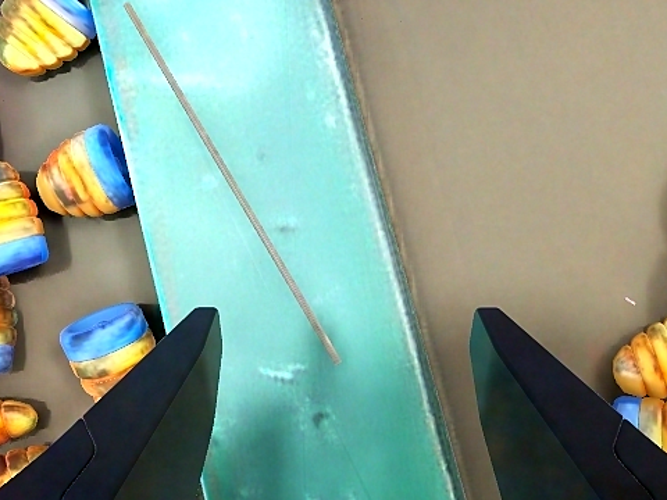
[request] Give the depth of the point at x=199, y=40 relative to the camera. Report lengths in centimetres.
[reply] 20.2
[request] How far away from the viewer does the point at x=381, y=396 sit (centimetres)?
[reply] 19.5
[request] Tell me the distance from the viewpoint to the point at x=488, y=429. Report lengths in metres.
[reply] 0.108
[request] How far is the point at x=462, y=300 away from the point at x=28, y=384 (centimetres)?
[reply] 15.0
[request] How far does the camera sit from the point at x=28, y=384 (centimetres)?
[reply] 21.5
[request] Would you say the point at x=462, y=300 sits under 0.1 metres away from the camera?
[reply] No.
